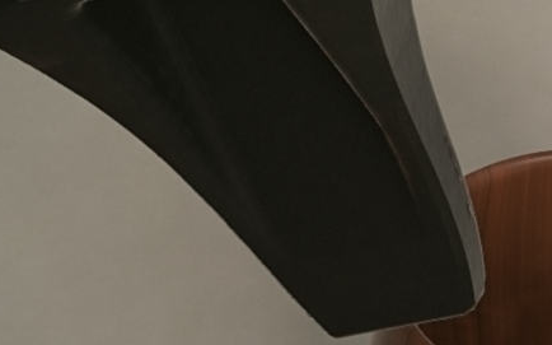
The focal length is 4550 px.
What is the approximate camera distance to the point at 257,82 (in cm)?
54.5

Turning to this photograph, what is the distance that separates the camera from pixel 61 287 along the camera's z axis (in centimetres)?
87.4

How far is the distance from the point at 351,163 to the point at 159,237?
33.7 cm

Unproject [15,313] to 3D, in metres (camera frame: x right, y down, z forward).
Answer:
(-0.050, 0.027, 0.869)

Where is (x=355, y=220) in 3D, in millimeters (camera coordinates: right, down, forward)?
(10, 6, 553)

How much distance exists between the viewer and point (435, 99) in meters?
0.547

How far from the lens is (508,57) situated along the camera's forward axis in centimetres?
92.1

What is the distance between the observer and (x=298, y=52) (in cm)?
54.1

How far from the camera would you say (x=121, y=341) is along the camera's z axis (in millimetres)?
861

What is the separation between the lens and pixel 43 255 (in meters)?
0.882

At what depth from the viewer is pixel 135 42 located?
53.9 cm

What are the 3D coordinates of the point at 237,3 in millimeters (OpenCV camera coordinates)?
(-5, -20, 539)

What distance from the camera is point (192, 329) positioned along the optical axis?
0.863 metres
